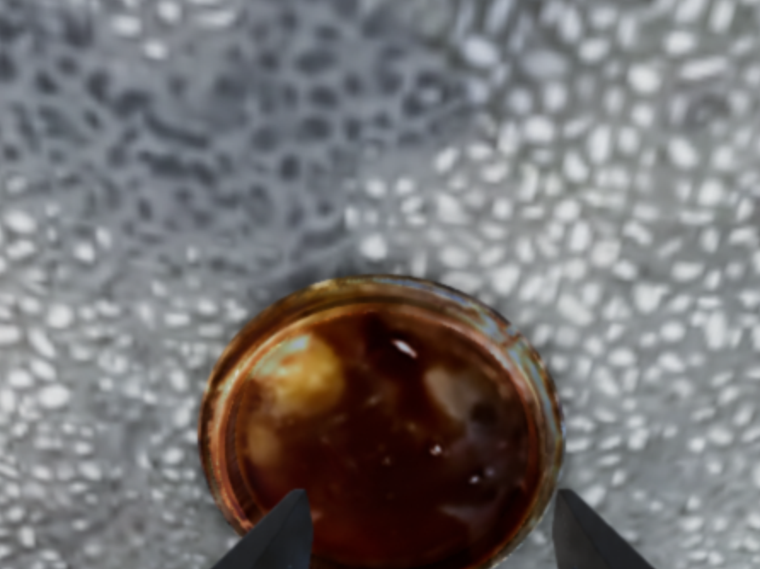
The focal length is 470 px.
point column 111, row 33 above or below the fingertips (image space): Above
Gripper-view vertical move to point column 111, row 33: Up
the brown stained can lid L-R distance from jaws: 2 centimeters left
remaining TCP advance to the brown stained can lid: 3 centimeters
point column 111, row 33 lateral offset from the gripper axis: 8 centimeters left
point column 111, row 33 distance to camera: 11 centimeters
